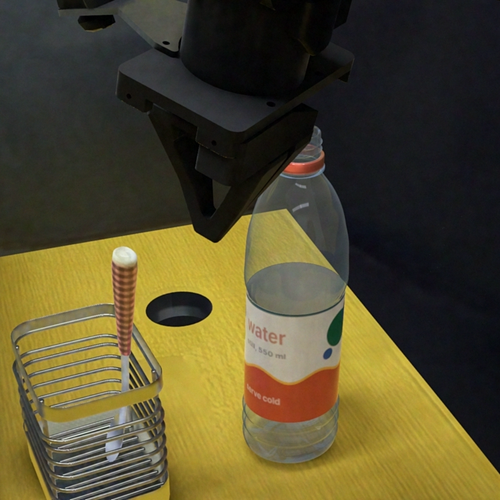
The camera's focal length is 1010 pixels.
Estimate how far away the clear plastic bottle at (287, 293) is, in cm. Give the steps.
Physical span ≈ 6.1 cm
Edges: (246, 293), (344, 295)
Apparent span = √((344 − 246)² + (295 − 293)²) = 98 px
Distance from the camera = focal length × physical span / apparent span = 1010 × 6.1 / 98 = 62.9 cm
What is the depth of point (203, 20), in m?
0.418
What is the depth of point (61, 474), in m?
0.669
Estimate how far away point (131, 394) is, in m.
0.585
